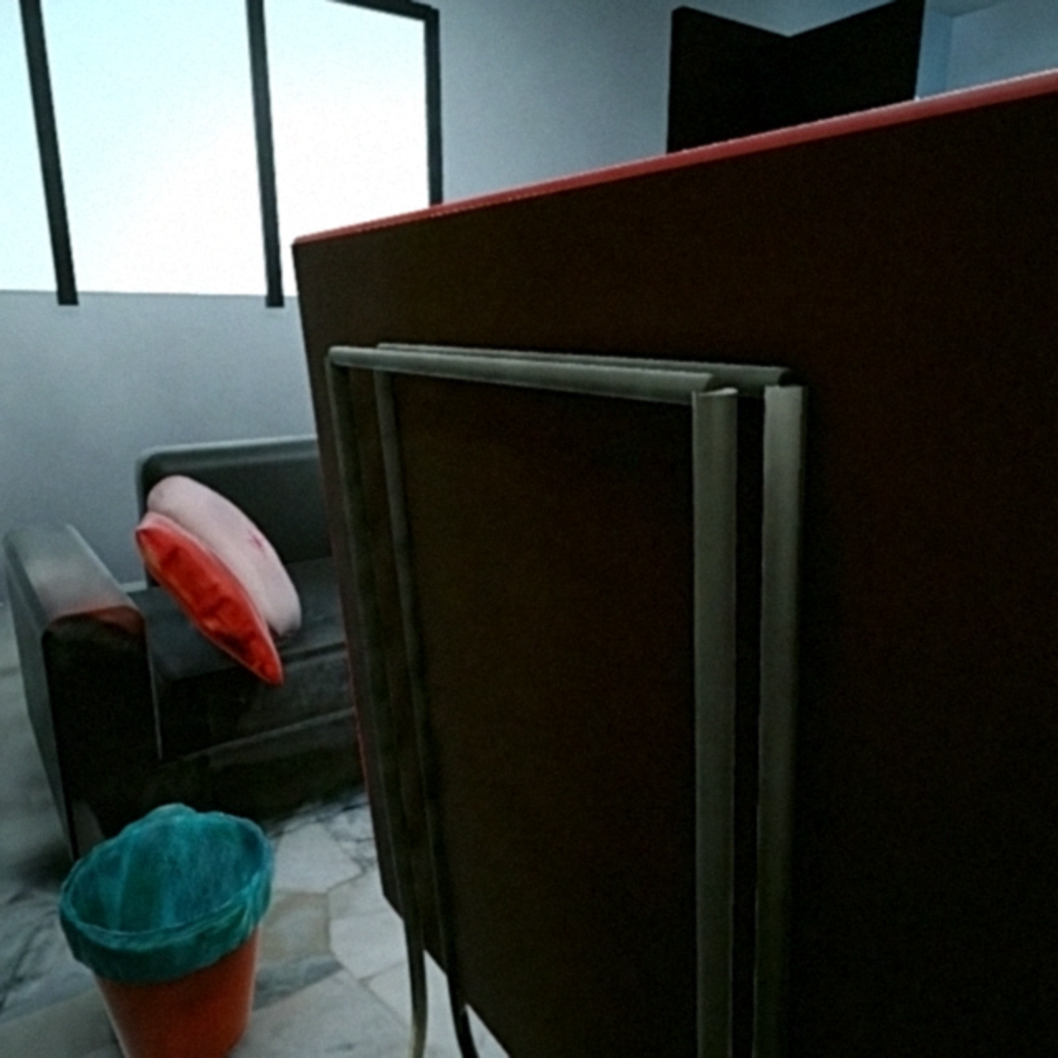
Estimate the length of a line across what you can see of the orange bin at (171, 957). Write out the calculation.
Actual span ≈ 27.3 cm
Edges: (58, 913), (257, 949)
Apparent span = √((257 - 58)² + (949 - 913)²) = 202 px
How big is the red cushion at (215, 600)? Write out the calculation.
Actual span ≈ 37.9 cm
Edges: (144, 517), (282, 679)
Apparent span = √((282 - 144)² + (679 - 517)²) = 213 px
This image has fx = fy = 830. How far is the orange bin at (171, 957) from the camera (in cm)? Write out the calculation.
Depth = focal length · actual span / apparent span = 830 · 27.3 / 202 = 112.2 cm
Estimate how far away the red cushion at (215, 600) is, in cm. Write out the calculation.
Depth = focal length · actual span / apparent span = 830 · 37.9 / 213 = 147.7 cm
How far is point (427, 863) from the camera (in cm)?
100.2
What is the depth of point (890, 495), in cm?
38.5
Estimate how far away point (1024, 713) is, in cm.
35.6
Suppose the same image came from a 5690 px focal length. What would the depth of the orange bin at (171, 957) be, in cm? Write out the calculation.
Depth = focal length · actual span / apparent span = 5690 · 27.3 / 202 = 769.0 cm
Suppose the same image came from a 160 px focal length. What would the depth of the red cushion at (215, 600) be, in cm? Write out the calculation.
Depth = focal length · actual span / apparent span = 160 · 37.9 / 213 = 28.5 cm
